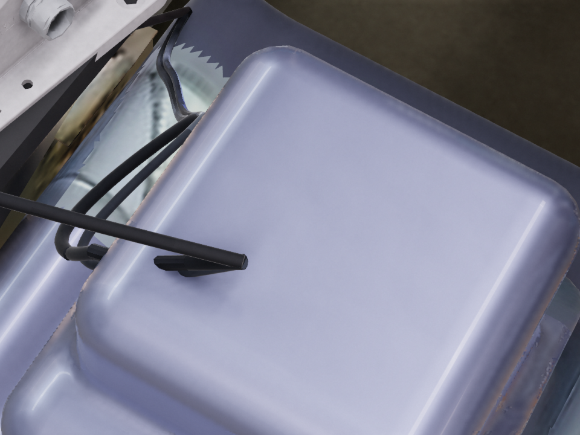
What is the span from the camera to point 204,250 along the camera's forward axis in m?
0.738

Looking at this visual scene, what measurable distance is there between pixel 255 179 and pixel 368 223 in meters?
0.062

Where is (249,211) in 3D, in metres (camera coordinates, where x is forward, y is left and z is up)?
(0.787, 0.020, 0.003)

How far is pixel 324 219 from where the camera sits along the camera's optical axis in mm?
788

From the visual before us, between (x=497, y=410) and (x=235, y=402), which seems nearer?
(x=235, y=402)

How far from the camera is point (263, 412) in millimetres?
747

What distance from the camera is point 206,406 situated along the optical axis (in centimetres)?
75.7

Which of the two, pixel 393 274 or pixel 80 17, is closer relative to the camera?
pixel 393 274

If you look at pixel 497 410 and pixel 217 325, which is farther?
pixel 497 410

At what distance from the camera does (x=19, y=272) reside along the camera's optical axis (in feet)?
3.811

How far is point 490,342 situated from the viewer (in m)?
0.768

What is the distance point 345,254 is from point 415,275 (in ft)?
0.121

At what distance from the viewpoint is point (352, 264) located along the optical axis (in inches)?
30.62

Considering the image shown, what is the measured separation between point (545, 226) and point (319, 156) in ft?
0.396

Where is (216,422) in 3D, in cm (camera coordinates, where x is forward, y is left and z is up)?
(76.1, 3.6, -10.0)

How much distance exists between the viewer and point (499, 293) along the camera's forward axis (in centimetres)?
77.7

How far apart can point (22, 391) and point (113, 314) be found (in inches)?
3.72

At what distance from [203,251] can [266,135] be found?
0.315 feet

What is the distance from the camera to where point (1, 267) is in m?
1.171

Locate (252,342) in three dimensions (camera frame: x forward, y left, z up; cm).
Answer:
(75.5, 1.8, -6.1)

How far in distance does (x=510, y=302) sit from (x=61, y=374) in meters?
0.239
